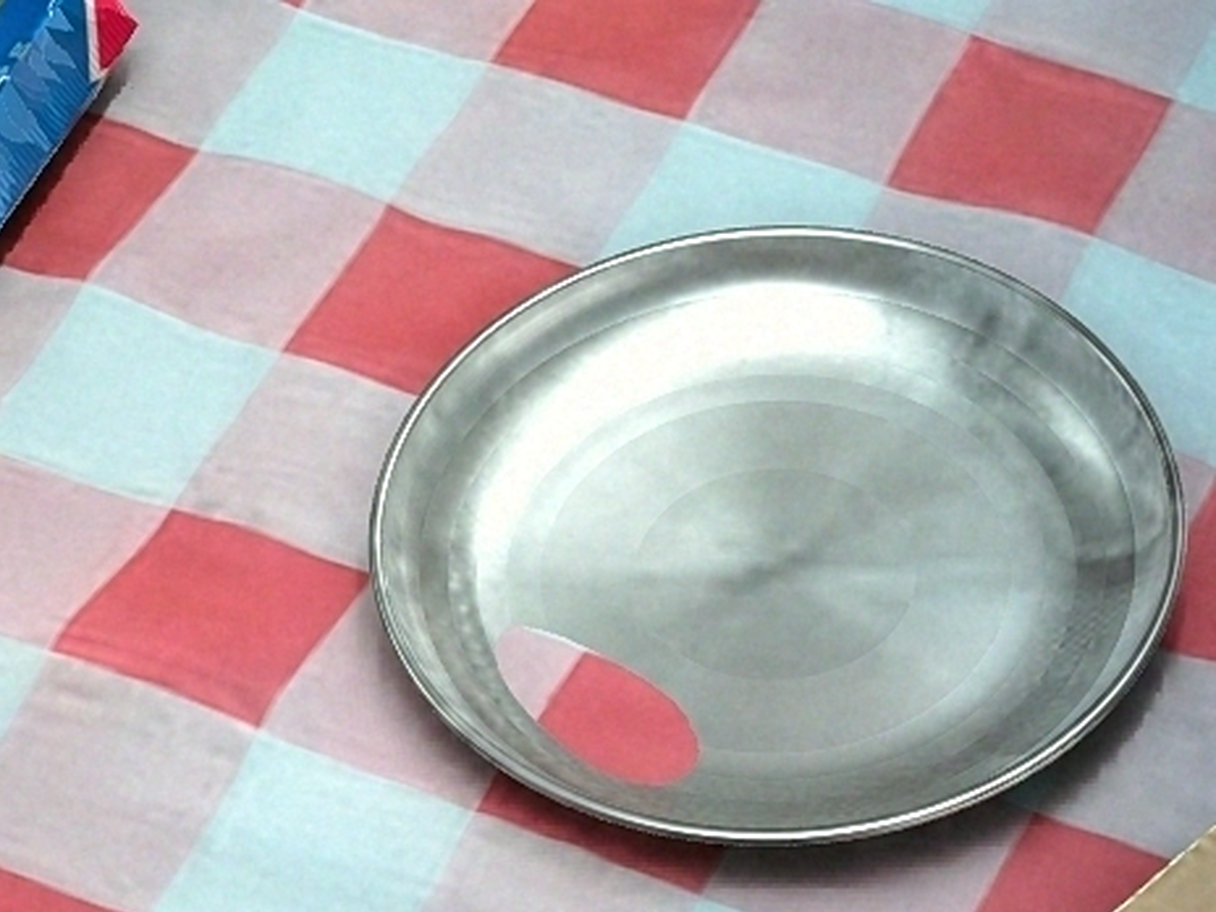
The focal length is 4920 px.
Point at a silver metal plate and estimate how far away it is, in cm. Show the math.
Pixel: (782, 412)
Endpoints: (370, 535), (1187, 535)
Apparent size = 1187 - 370 = 817 px
True size ~ 13.7 cm
Distance = focal length * true size / apparent size = 4920 * 13.7 / 817 = 82.5 cm
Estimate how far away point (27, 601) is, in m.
0.84
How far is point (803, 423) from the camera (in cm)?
85.5
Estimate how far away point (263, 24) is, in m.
0.94
